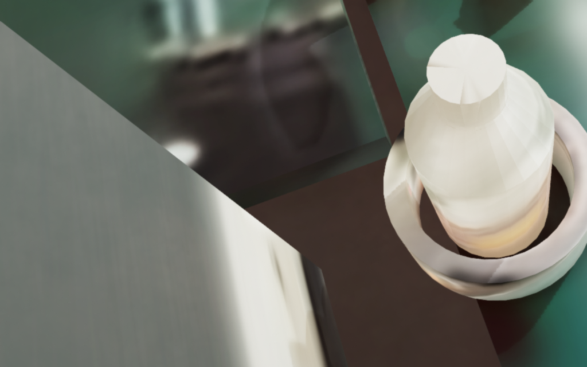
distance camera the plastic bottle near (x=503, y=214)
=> 301 mm
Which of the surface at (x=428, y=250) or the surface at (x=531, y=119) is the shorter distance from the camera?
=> the surface at (x=531, y=119)
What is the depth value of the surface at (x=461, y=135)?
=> 257 mm
